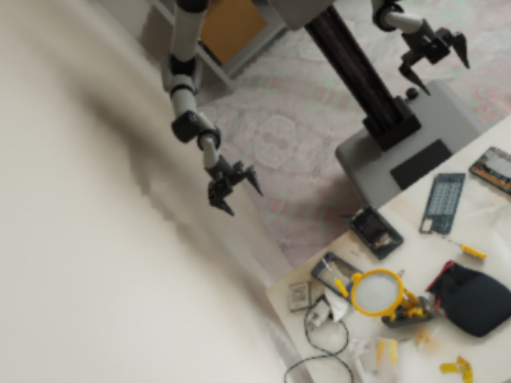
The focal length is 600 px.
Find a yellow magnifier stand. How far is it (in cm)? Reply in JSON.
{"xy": [385, 301], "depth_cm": 111.9}
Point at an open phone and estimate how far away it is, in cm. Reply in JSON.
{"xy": [496, 167], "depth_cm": 132.5}
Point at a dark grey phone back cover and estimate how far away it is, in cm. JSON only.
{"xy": [447, 204], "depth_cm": 136.0}
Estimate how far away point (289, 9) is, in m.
1.623
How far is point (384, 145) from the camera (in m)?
2.185
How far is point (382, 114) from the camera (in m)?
2.104
